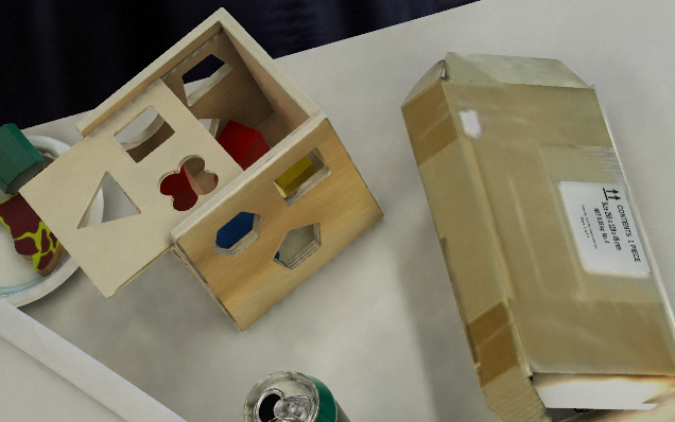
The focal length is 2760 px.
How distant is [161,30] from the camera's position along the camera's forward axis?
317.1 cm

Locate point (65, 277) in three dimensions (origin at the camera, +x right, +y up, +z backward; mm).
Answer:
(-205, -50, -2083)

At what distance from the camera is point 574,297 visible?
1850 mm

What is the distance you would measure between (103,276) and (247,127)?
0.20 m

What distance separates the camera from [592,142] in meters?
1.95

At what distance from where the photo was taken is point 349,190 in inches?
78.48

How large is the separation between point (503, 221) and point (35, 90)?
139.9cm

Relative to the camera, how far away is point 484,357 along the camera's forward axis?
5.995 feet

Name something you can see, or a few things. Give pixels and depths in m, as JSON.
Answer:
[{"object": "cardboard box", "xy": [606, 323], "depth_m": 1.845}, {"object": "wooden shape sorter box", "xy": [251, 263], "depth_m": 1.980}]

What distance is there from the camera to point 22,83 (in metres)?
3.20

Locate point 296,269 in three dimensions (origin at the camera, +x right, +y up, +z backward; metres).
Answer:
(-0.030, -0.043, -2.017)

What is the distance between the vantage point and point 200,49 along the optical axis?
2.01m

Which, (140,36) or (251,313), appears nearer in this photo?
(251,313)

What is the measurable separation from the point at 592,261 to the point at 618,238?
3.4 centimetres

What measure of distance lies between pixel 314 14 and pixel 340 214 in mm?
1131

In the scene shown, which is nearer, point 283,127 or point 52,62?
point 283,127

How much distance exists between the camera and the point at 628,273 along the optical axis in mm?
1883

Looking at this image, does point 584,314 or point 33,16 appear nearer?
point 584,314
